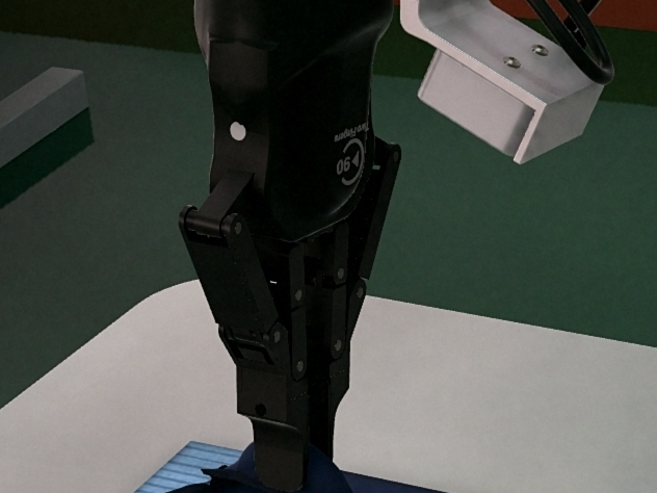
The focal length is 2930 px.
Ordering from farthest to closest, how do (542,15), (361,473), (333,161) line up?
(361,473)
(333,161)
(542,15)

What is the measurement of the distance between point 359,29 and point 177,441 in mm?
430

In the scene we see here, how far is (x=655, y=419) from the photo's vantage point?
135.4cm

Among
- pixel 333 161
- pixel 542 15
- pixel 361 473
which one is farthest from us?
pixel 361 473

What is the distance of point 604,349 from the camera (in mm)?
1419

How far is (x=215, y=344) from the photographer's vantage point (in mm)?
1469

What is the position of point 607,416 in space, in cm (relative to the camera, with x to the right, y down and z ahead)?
(12.9, 7.9, 136.1)

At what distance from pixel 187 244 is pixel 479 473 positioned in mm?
362

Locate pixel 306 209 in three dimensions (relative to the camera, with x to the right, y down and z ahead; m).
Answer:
(-0.008, -0.013, 1.019)

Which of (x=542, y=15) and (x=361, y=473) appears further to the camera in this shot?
(x=361, y=473)

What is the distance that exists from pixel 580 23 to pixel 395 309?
510 millimetres

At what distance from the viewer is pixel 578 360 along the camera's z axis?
1.41 metres

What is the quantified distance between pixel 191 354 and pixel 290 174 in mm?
464

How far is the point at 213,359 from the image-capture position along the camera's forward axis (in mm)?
1455

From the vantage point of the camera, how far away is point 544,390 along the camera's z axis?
1390 millimetres

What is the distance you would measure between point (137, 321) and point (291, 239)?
492 mm

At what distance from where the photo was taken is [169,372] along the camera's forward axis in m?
1.45

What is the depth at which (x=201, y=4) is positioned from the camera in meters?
1.00

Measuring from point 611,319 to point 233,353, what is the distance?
201.6 cm

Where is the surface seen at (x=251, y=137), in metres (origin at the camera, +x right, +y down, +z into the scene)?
(-0.026, -0.037, 1.000)

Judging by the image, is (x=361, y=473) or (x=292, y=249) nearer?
(x=292, y=249)

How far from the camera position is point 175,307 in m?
1.51
